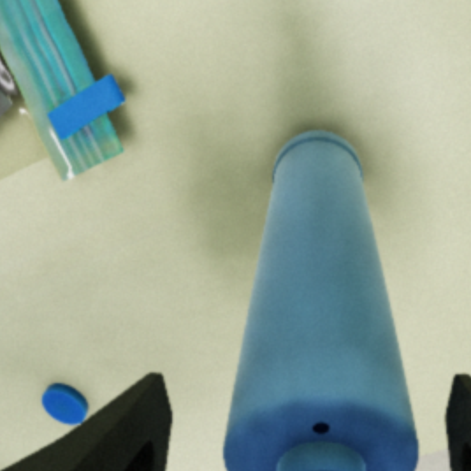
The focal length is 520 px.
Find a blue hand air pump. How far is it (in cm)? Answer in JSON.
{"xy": [334, 450], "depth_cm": 9.3}
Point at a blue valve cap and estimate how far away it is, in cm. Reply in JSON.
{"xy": [57, 405], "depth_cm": 34.0}
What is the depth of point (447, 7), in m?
0.22
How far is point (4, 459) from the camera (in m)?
0.40
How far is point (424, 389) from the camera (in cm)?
33.5
